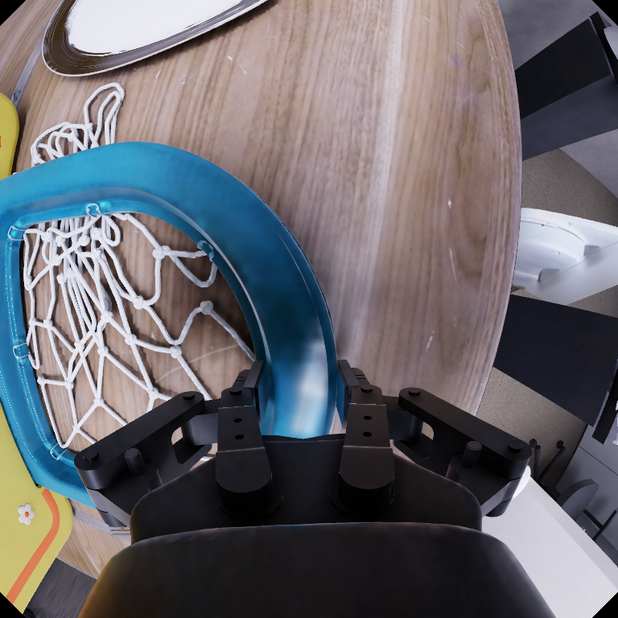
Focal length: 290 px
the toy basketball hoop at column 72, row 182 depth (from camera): 4.4 in
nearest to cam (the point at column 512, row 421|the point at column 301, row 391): the point at column 301, row 391
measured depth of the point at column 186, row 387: 6.9 in
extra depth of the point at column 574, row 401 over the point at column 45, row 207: 5.4 in
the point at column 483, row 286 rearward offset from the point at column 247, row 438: 4.1 in
